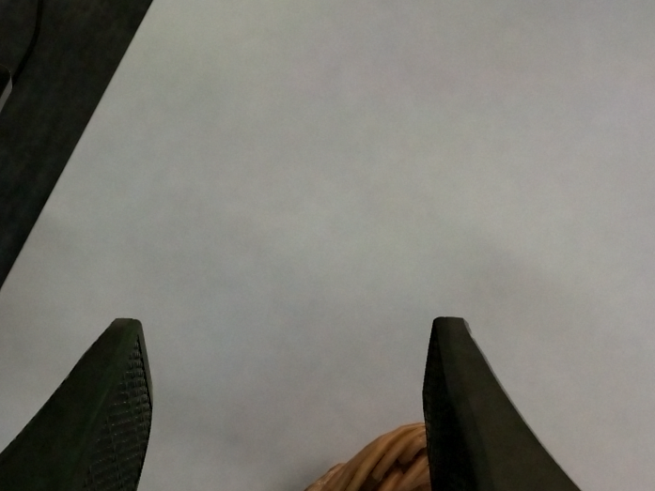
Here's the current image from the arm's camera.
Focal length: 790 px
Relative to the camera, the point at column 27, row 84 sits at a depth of 925 millimetres.
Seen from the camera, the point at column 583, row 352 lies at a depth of 300 millimetres.
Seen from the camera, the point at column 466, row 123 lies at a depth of 279 millimetres.
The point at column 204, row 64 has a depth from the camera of 246 millimetres.
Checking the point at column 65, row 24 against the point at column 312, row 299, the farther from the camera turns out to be the point at column 65, row 24.
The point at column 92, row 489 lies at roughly 120 millimetres from the camera.
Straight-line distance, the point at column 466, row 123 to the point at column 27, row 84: 775 millimetres.
